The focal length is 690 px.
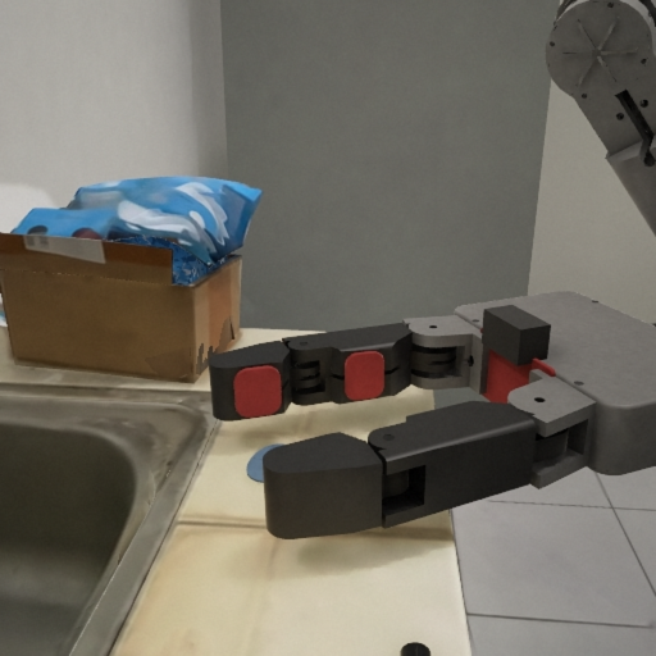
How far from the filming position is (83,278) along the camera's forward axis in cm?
53.7

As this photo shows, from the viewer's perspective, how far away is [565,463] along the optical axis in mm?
384

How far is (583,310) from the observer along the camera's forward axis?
0.511 meters

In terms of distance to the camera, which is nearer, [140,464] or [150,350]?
[140,464]

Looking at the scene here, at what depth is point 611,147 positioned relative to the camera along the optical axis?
1.772ft

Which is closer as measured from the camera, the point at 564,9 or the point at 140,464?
the point at 140,464

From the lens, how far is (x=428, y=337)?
1.561 ft

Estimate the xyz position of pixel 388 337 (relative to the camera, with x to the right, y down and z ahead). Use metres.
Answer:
(0.042, 0.007, 0.473)

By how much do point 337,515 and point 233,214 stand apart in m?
0.321

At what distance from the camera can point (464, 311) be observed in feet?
1.681

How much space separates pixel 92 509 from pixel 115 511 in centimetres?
2.2

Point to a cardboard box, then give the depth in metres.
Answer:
(48, 311), 0.564 metres

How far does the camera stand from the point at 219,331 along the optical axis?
596mm

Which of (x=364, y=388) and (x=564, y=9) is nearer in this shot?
(x=364, y=388)

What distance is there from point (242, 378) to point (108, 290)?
0.540 ft

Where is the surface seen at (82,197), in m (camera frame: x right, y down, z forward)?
(-0.225, -0.119, 0.637)

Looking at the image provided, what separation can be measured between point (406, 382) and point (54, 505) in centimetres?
28.3

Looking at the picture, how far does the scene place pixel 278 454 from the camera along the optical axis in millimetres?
339
